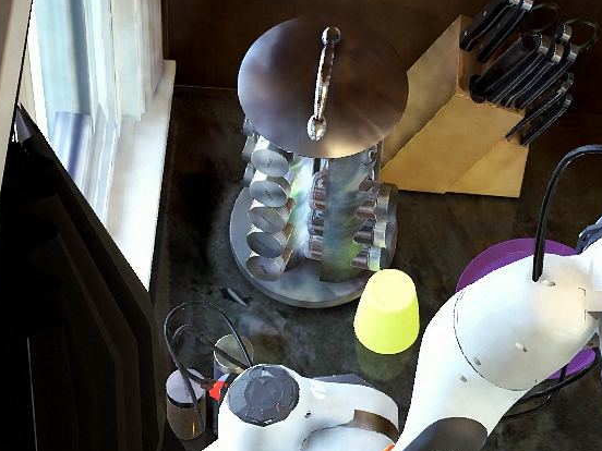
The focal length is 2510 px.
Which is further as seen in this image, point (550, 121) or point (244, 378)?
point (550, 121)

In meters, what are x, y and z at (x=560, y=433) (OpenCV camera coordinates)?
(0.292, 0.234, 2.831)

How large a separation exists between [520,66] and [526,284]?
0.578 m

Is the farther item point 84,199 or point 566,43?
point 566,43

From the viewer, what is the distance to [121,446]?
193.2cm

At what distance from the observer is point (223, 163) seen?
300.4cm

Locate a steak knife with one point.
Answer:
(539, 108)

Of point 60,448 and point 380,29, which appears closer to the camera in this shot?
point 60,448

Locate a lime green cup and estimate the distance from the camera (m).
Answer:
(385, 307), 2.812 m

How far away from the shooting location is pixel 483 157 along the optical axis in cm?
291.4

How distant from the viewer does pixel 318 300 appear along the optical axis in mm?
2880

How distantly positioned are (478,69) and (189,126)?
1.291ft

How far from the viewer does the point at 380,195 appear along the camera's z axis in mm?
2748

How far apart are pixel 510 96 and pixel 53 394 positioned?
121.7 cm

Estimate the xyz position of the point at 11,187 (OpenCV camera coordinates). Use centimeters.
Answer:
(-19.5, -2.5, 168.9)

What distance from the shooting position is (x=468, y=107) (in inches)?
111.12

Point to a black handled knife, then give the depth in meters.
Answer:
[509,81], 2.776 meters

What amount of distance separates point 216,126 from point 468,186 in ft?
1.033

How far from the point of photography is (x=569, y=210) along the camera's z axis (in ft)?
9.791

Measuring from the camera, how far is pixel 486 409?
230.5 cm
